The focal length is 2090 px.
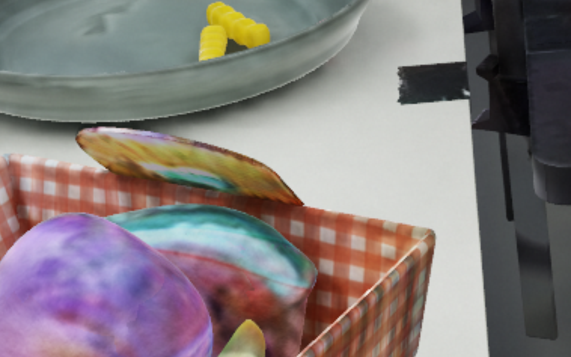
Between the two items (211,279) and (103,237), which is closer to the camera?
(103,237)

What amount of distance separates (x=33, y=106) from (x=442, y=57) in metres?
0.212

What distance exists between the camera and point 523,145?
118.1 centimetres

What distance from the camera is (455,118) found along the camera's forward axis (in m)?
1.005

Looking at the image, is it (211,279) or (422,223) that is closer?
(211,279)

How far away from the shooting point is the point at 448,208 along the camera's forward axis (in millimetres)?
917

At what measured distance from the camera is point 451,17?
3.703ft

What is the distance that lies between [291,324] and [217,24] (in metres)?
0.447

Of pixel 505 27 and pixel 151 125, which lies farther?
pixel 505 27

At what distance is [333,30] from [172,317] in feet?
1.432

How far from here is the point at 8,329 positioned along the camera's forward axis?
0.626 metres

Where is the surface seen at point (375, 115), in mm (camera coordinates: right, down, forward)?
(44, -31, 1018)

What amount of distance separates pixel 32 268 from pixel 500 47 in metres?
0.575

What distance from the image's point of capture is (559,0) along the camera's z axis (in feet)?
3.705

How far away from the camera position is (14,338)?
624 mm

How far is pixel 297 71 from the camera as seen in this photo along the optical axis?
1.046 metres

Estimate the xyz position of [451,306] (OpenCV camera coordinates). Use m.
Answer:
(0.066, 0.051, 0.836)
